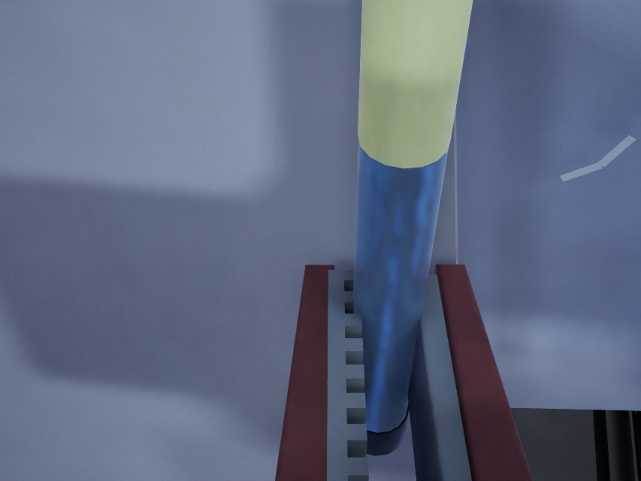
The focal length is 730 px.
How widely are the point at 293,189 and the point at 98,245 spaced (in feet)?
0.144

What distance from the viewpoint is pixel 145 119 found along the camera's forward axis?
113 millimetres

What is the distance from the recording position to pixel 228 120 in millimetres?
110

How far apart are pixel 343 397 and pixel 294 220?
51mm

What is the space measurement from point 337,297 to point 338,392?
0.015m

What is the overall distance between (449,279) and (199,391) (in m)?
0.098

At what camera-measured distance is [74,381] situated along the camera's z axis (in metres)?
0.182

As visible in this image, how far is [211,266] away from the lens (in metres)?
0.137

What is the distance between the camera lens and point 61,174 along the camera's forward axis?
4.98 inches

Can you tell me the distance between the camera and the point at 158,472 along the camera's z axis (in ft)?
0.708

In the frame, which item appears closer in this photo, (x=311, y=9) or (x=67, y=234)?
(x=311, y=9)

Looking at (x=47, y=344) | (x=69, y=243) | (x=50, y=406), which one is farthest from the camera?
(x=50, y=406)

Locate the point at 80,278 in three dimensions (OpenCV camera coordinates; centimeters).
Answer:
(-4.8, 0.8, 14.8)

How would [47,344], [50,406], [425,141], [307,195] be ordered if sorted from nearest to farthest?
[425,141] < [307,195] < [47,344] < [50,406]

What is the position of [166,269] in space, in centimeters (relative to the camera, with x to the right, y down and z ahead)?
(-2.9, 0.6, 14.0)

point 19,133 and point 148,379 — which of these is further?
point 148,379

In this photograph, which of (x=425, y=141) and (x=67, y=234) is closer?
(x=425, y=141)

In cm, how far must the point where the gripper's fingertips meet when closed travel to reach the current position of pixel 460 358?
2.0

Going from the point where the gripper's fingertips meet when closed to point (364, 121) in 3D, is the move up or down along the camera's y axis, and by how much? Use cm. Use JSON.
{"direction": "up", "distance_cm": 2.2}

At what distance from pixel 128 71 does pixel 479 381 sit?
0.218ft

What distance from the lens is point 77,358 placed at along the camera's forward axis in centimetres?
17.3

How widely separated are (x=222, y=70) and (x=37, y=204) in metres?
0.051

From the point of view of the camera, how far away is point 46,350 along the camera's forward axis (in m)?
0.173

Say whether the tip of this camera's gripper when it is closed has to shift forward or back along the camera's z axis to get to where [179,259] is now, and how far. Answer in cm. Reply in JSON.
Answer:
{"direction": "forward", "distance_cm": 3.7}

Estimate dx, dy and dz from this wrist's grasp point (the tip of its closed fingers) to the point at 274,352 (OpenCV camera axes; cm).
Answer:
(-1.8, 1.2, 5.5)

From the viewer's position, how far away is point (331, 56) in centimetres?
9.9

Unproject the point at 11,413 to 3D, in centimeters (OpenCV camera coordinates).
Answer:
(-8.5, 4.8, 20.4)
